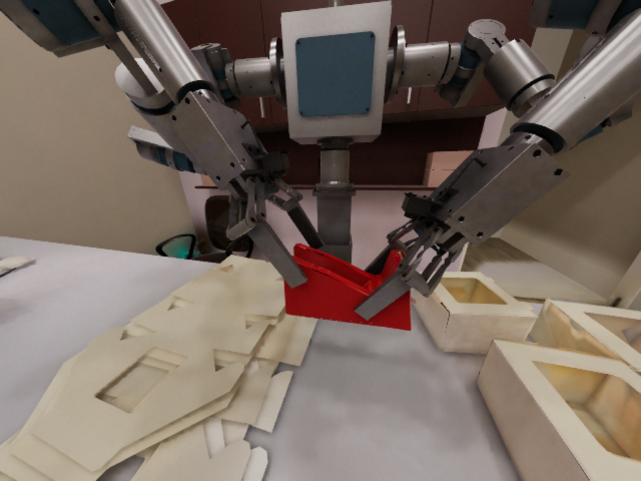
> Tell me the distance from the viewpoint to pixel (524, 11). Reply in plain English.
I'd estimate 921 mm.
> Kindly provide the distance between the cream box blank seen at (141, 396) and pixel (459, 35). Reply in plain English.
Straight line: 1810 mm.
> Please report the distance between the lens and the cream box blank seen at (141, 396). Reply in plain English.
Roughly 254 mm.
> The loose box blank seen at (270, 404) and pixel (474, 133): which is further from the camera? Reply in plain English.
My answer is pixel (474, 133).
